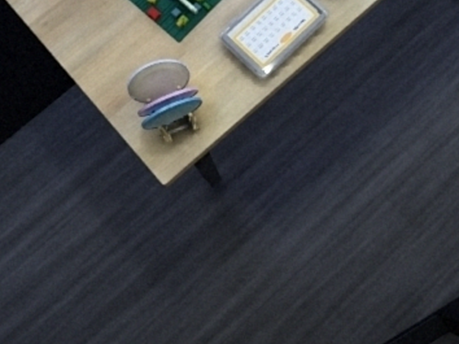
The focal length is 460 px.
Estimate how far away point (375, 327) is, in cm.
163.7
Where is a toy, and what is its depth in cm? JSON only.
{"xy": [173, 5], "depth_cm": 94.9}
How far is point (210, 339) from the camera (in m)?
1.649
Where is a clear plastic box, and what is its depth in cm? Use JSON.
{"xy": [266, 47], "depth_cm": 88.2}
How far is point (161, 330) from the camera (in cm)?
166.3
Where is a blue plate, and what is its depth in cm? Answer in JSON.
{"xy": [165, 116], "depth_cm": 80.1}
